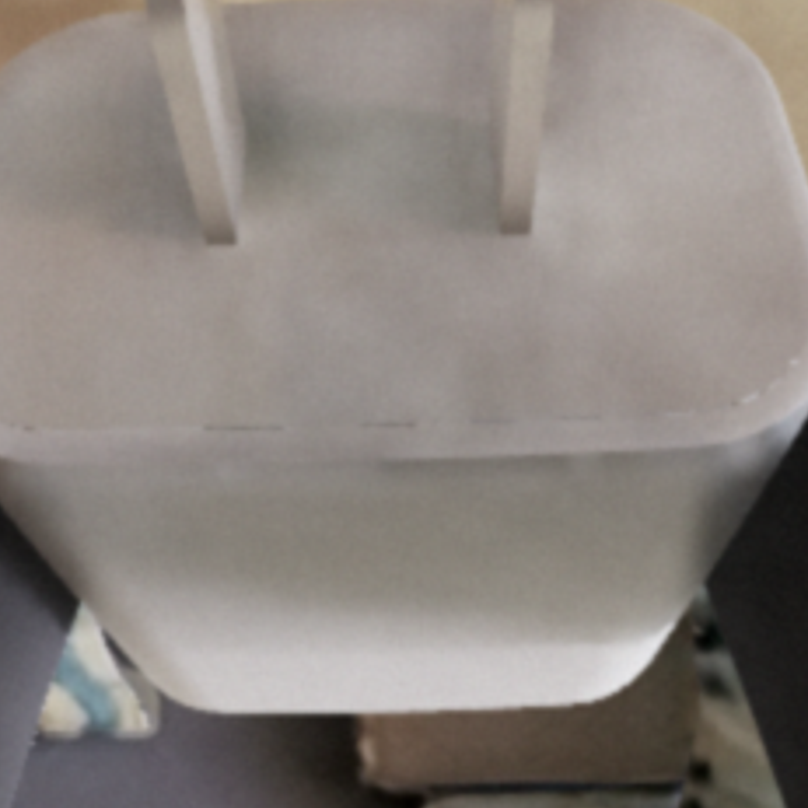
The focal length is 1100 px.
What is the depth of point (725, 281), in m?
0.045
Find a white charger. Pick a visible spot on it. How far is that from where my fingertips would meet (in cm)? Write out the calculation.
Where the fingertips would meet: pixel (384, 374), depth ≈ 7.5 cm
White charger: pixel (267, 320), depth ≈ 4.5 cm
Forward = object depth - fingertip depth = 4.5 - 7.5 = -3.0 cm
Right of the fingertips ≈ -0.5 cm
Down from the fingertips ≈ -0.4 cm
Distance = √(forward² + right² + down²) = √((-3.0)² + (-0.5)² + (-0.4)²) = 3.1 cm
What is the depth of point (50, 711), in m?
1.174
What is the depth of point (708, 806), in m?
0.949
